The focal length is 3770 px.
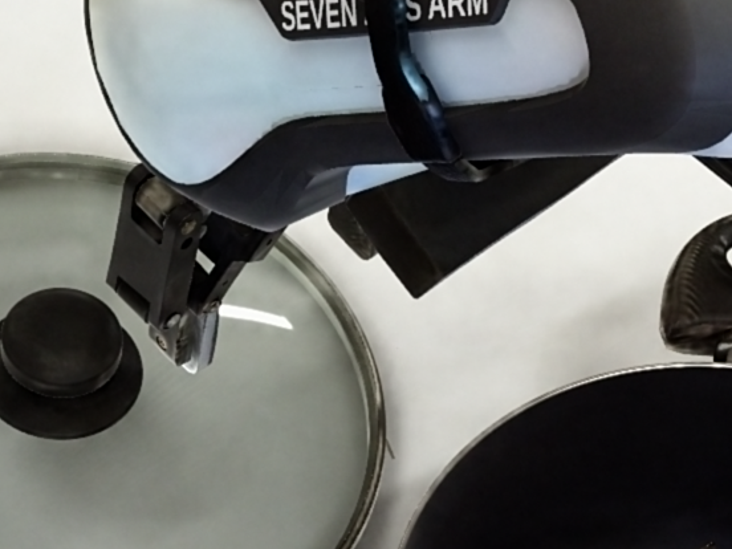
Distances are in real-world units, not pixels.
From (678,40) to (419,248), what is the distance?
11.21 inches

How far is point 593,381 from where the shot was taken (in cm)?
132.0

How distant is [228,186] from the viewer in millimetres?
948

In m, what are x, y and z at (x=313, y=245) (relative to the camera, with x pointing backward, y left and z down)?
(-1.479, 0.021, -0.011)

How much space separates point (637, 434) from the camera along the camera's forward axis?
135.5 centimetres

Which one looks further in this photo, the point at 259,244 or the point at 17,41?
the point at 17,41

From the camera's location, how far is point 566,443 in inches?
52.89

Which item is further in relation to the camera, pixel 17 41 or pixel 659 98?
pixel 17 41

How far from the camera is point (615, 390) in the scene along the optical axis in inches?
52.35

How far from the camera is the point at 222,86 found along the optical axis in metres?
0.927

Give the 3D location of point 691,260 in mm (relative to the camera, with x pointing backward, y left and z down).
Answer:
(-1357, -117, -5)

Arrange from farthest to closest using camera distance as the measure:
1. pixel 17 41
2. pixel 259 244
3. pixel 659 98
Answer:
pixel 17 41 > pixel 259 244 > pixel 659 98

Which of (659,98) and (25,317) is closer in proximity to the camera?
(659,98)

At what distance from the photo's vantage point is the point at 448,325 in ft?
4.798

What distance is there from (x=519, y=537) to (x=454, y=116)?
535 mm

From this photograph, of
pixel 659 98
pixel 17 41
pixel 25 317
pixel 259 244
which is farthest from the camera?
pixel 17 41

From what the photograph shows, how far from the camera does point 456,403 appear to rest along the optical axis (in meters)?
1.440

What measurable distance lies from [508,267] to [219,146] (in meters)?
0.551

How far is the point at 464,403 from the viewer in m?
1.440

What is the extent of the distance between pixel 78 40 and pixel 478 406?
0.768 feet

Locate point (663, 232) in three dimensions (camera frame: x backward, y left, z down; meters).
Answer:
(-1.503, -0.118, -0.017)

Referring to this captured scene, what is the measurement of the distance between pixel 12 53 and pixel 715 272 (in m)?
0.329

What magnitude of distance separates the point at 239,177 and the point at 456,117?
0.334 ft
